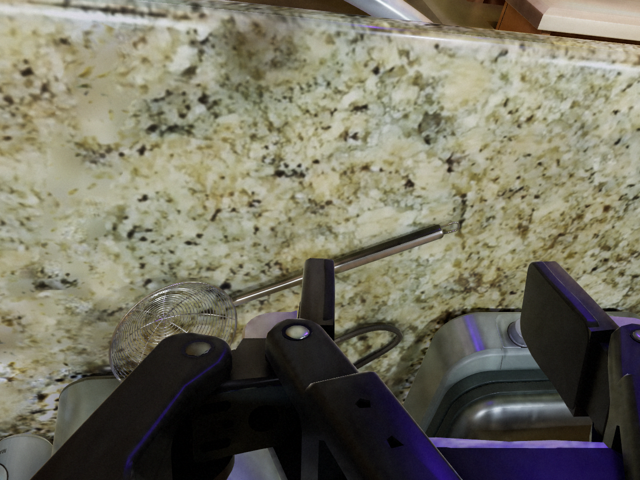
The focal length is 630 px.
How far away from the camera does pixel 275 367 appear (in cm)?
11.3

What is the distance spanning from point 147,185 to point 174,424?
0.504 metres

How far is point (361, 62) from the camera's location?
0.537 meters

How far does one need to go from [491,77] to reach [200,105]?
0.855 ft

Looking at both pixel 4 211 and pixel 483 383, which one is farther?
pixel 483 383

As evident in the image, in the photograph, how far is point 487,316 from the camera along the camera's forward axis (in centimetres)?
75.4

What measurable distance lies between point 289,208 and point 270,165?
0.055 metres

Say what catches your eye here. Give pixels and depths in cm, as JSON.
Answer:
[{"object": "wire skimmer strainer", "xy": [249, 296], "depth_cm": 66.8}]

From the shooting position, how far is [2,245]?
590 millimetres

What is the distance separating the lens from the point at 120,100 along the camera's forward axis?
51.9 centimetres

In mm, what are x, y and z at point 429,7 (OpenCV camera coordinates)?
(125, -265, 723)

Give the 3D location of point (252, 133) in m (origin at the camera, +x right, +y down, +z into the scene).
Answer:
(-0.060, -0.095, 0.562)

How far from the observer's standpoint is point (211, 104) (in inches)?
21.12

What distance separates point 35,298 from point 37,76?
24.7 cm

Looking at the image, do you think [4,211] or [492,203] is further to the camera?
[492,203]

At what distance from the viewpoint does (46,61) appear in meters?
0.487

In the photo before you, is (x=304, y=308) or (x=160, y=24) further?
(x=160, y=24)

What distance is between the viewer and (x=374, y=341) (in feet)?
2.578
